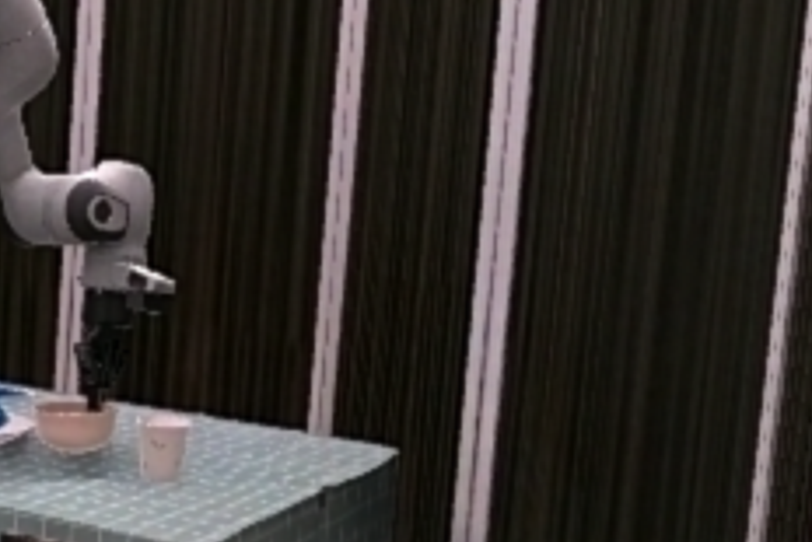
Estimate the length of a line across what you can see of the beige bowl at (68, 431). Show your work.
Actual size ≈ 10.8 cm
Opposite edges: (35, 426), (115, 426)
Size in the image = 115 - 35 = 80 px
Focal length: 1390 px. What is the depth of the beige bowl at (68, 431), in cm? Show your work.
Distance = focal length · actual size / size in the image = 1390 · 10.8 / 80 = 187.7 cm
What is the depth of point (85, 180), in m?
1.870
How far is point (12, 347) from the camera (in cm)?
297.8
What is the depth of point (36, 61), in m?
1.764
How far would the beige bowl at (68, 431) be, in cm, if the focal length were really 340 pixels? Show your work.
Distance = focal length · actual size / size in the image = 340 · 10.8 / 80 = 45.9 cm
